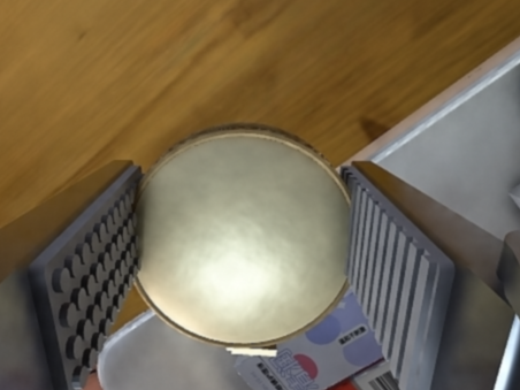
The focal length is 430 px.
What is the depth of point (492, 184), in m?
0.20
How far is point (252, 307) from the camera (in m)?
0.10
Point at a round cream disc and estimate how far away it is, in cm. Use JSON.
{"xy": [234, 191], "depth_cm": 8.7}
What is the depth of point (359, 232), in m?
0.09
